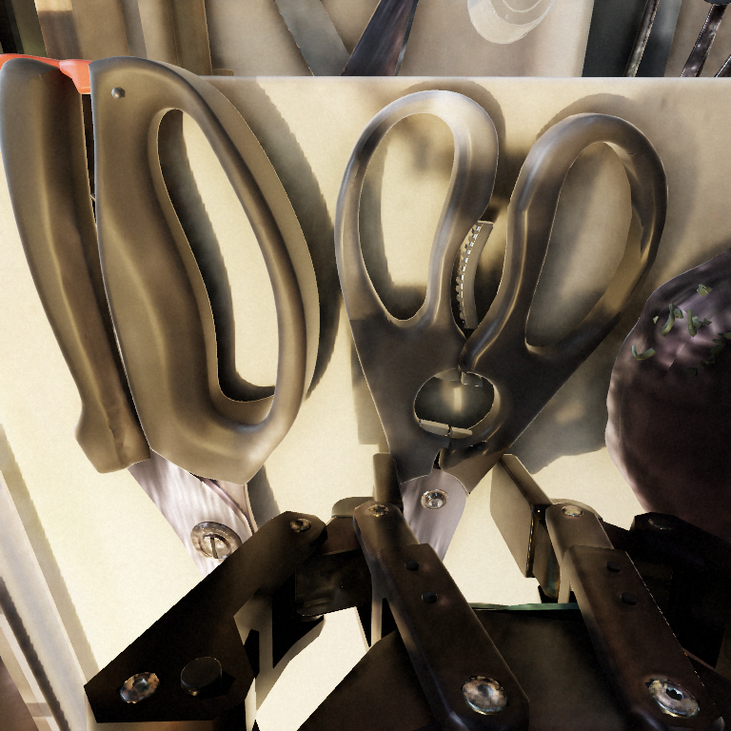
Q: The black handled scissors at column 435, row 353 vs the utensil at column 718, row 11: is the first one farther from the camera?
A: No
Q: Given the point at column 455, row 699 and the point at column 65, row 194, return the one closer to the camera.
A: The point at column 455, row 699
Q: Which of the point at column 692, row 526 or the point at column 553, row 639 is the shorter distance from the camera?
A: The point at column 553, row 639
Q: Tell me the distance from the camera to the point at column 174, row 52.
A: Approx. 24 centimeters
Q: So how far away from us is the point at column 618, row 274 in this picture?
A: Approx. 13 centimeters
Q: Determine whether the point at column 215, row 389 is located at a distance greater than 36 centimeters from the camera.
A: No
